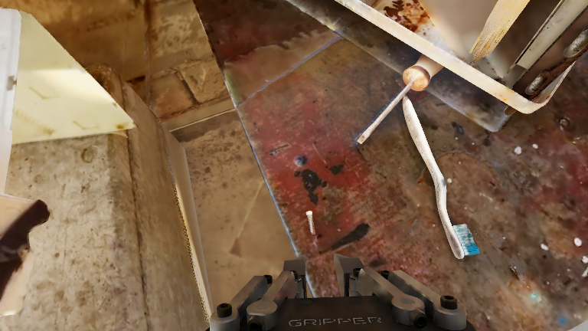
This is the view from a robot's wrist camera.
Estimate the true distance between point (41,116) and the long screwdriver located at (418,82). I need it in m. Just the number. 0.611
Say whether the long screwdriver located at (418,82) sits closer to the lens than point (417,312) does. no
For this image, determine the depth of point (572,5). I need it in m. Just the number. 0.249
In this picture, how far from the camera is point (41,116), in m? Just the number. 0.551
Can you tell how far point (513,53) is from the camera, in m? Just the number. 0.339
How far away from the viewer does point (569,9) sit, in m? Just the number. 0.252
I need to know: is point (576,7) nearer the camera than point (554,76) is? yes
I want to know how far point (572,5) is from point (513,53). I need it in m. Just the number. 0.092
